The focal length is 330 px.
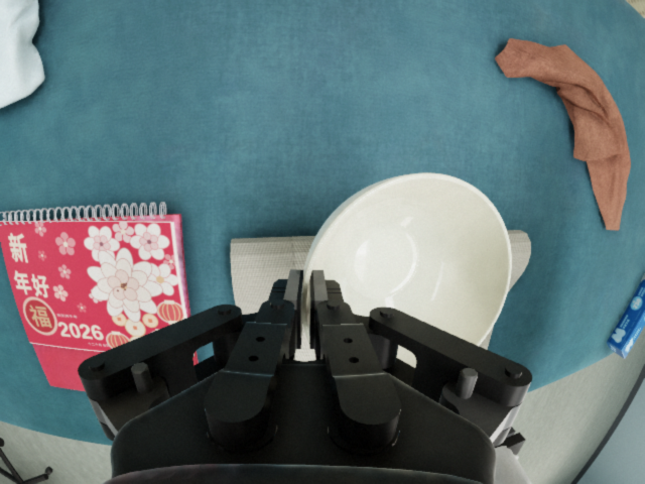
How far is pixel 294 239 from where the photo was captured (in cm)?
26.6

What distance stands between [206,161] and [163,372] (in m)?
0.213

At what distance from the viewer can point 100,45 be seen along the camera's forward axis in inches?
8.20

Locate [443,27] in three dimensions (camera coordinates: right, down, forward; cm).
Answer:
(12.0, -21.2, 26.1)

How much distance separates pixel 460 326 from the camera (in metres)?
0.187

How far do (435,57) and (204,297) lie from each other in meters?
0.319

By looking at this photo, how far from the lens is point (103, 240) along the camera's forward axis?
0.246 metres

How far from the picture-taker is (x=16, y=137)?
20.9 centimetres

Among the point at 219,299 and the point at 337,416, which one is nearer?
the point at 337,416

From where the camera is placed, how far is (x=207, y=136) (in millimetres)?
253

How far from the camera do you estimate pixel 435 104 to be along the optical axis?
282 mm

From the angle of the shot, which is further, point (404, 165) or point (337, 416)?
point (404, 165)

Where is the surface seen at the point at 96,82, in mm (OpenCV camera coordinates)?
(-200, -141, 217)

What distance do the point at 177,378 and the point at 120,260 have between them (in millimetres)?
217

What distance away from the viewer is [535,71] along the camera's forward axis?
0.274 m

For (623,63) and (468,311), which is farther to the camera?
(623,63)

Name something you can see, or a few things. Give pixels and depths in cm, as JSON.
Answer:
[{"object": "red desk calendar", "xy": [55, 272], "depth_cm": 24.3}, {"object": "reddish-brown cloth", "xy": [582, 97], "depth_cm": 28.0}, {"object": "blue toothpaste box", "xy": [620, 339], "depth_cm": 43.7}]

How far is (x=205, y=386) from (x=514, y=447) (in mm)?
653
